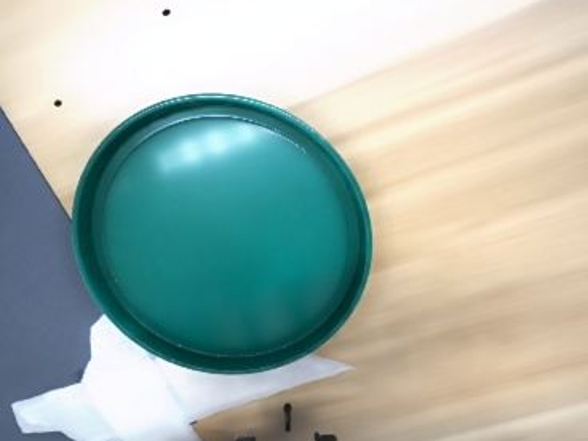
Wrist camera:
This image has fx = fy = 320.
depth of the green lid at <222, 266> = 97 mm.
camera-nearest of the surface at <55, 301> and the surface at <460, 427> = The surface at <55, 301>.
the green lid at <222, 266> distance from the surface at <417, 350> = 75 mm.
